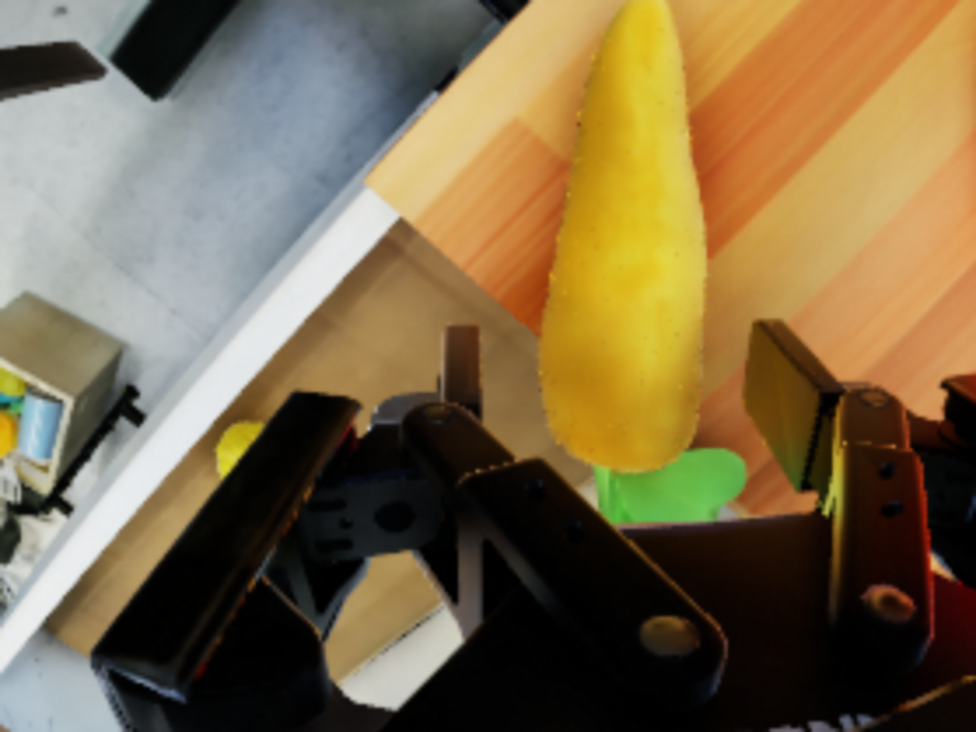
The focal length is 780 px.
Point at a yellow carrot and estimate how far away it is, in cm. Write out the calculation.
Location: (603, 344)
Opposite edges: (549, 276), (706, 252)
Size in pixels = √((706 − 549)² + (276 − 252)²) = 159 px
True size ≈ 3.4 cm
Distance from the camera = focal length × true size / size in pixels = 780 × 3.4 / 159 = 16.7 cm
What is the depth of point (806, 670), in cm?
7.0
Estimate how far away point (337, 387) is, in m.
0.301
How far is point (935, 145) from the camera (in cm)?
17.7
